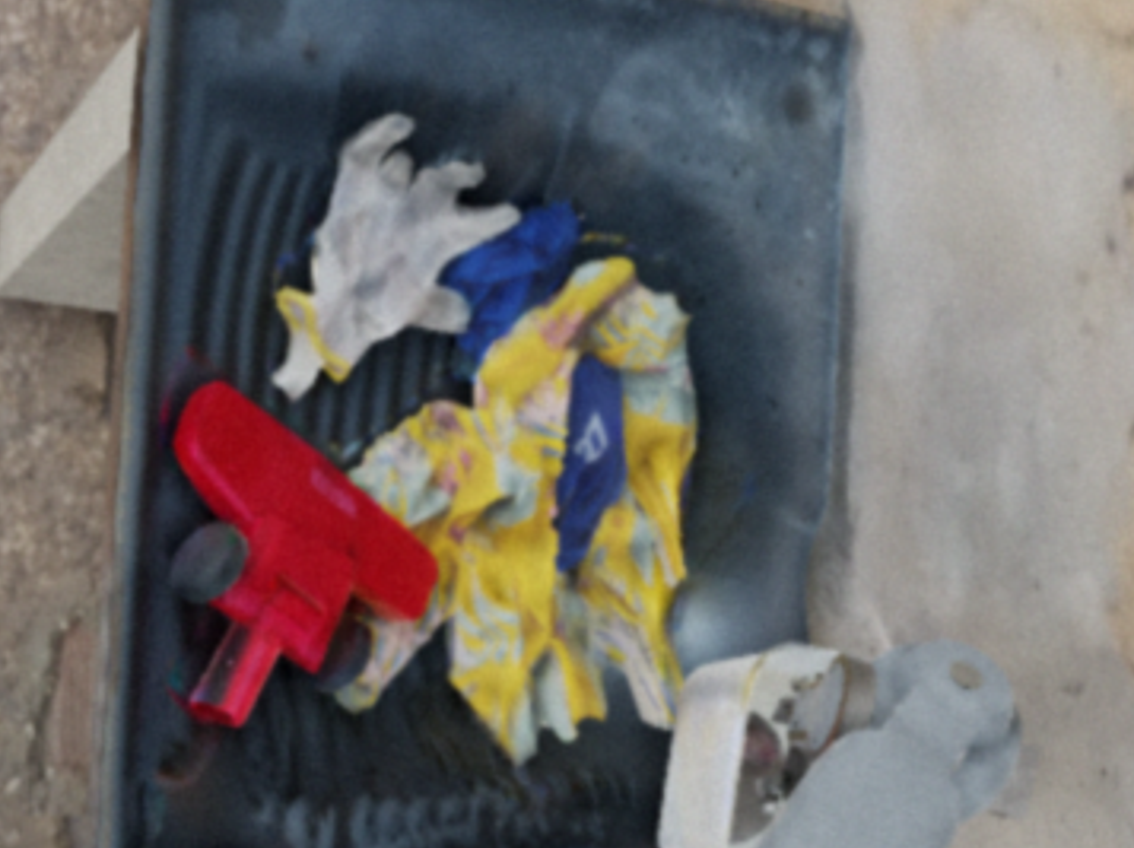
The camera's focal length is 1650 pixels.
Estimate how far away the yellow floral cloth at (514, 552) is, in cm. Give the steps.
Physical span ~ 32.0 cm
Endpoints: (506, 761), (525, 314)
Span in pixels = sqrt((525 - 506)**2 + (761 - 314)**2) = 447 px
Distance from the camera = focal length * physical span / span in pixels = 1650 * 32.0 / 447 = 118.1 cm
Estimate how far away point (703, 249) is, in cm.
123.5
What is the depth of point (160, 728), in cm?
100.0
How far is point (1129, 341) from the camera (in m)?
0.974
